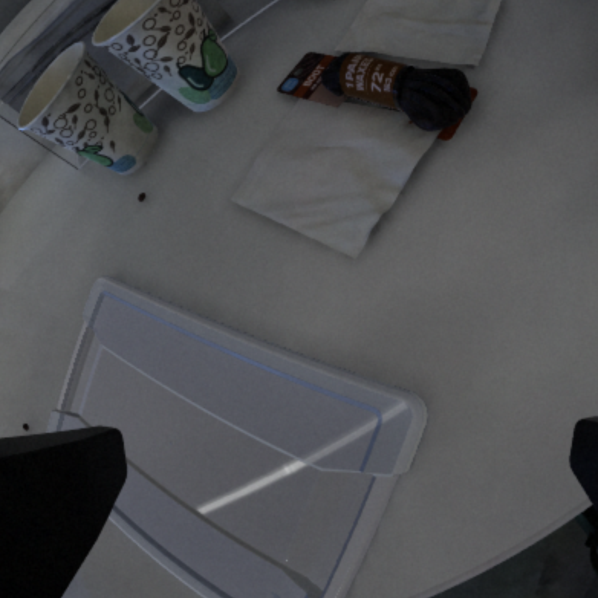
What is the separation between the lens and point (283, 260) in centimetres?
25.0

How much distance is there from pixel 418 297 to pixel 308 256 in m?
0.071

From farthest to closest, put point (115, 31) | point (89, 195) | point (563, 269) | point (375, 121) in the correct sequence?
point (89, 195) → point (115, 31) → point (375, 121) → point (563, 269)

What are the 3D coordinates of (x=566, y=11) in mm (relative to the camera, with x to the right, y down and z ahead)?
(196, -207, 201)

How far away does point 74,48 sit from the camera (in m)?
0.271

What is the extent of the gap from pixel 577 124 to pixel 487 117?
0.188ft

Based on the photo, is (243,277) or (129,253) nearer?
(243,277)

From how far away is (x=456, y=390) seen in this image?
187 millimetres

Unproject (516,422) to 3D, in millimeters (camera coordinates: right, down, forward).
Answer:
(101, 61, 170)

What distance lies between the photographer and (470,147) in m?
0.214

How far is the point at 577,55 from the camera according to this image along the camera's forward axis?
0.632 ft

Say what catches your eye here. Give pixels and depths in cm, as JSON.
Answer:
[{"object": "paper cup", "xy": [80, 120], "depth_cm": 27.1}, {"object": "white paper napkin", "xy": [303, 165], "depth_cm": 25.8}, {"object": "brown packet", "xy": [367, 81], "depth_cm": 22.8}]

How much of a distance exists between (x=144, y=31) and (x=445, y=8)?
0.227 m

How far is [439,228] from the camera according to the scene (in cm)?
21.1

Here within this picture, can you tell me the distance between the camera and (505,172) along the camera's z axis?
201 millimetres

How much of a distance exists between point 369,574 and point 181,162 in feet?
1.059

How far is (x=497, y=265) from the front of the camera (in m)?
0.192

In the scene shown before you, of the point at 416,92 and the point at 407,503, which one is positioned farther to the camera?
the point at 416,92
